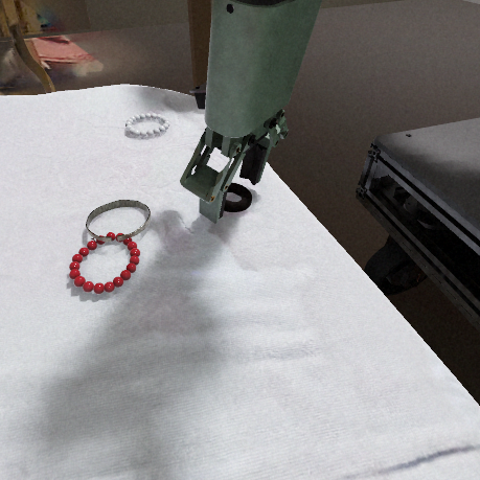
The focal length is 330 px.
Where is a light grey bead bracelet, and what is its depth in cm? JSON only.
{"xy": [162, 118], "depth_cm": 51.2}
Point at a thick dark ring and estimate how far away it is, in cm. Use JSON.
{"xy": [236, 187], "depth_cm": 37.0}
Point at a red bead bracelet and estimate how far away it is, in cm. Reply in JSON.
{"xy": [74, 264], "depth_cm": 28.7}
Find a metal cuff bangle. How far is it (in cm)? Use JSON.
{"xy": [91, 218], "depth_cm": 33.6}
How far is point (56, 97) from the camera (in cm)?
59.3
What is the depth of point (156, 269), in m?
0.291
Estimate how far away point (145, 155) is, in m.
0.444
